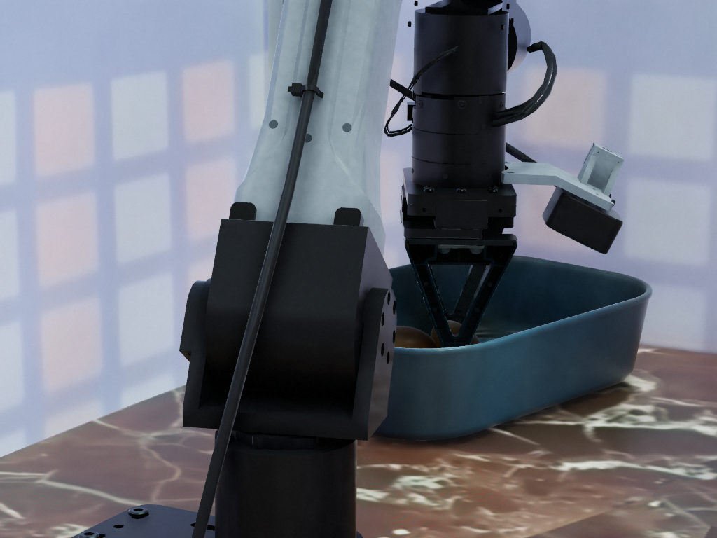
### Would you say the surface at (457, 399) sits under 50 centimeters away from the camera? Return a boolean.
False

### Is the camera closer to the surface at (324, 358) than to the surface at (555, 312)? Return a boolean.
True

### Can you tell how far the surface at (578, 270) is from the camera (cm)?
137.0 centimeters.

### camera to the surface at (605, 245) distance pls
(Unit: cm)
128.7 centimeters.

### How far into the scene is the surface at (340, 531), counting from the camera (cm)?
92.0 centimeters.

